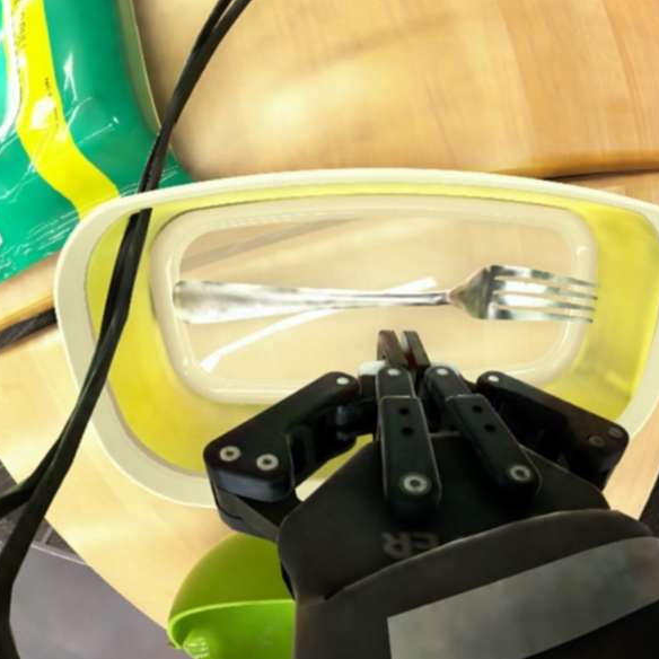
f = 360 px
Operator: Now find how far pixel (509, 423) is from the steel fork at (192, 298). Give it in cm. Digits only.
Robot: 14.4
Operator: Guess how far pixel (591, 93) is from the lens. Give it in cm. Digits only.
Robot: 12.6
Operator: how far pixel (595, 11) from pixel (199, 175)
Give it in cm. Digits only.
Robot: 23.4
Operator: Depth-wise, pixel (199, 175) or pixel (260, 602): which comes first?
Robot: pixel (260, 602)
Operator: Along the viewing direction, how far away is the steel fork at (192, 298) (cm)? Digits only.
Robot: 15.9
Operator: Tell me how far into the scene pixel (483, 16) sits, measured from the camera. Give it in cm. Digits only.
Robot: 11.5
